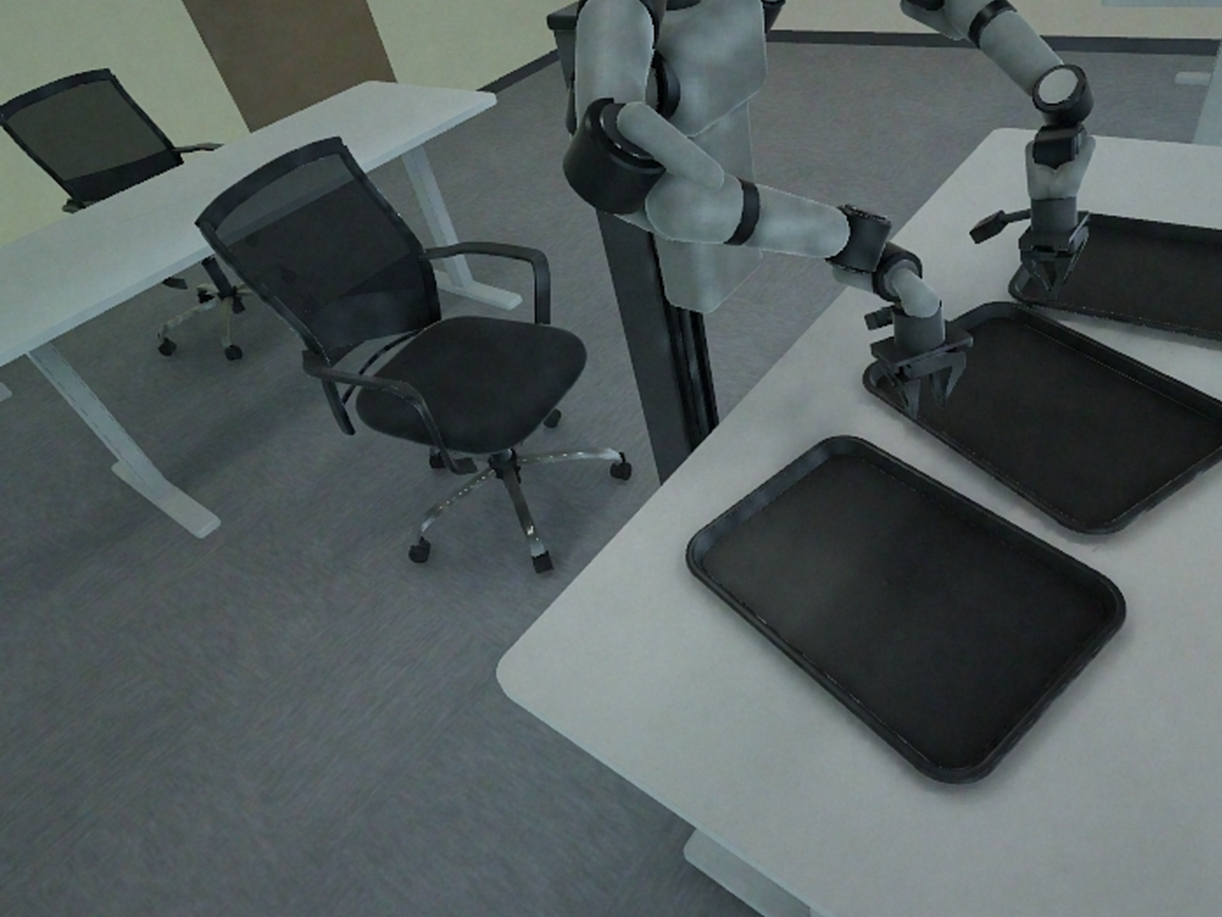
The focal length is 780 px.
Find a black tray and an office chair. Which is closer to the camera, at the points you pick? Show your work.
Black tray: at (903, 600), depth ≈ 86.8 cm
Office chair: at (353, 248), depth ≈ 185.4 cm
Depths: 86.8 < 185.4
Answer: black tray
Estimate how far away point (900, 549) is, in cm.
92.0
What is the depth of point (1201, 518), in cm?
89.0
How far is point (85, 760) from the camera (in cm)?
175.8
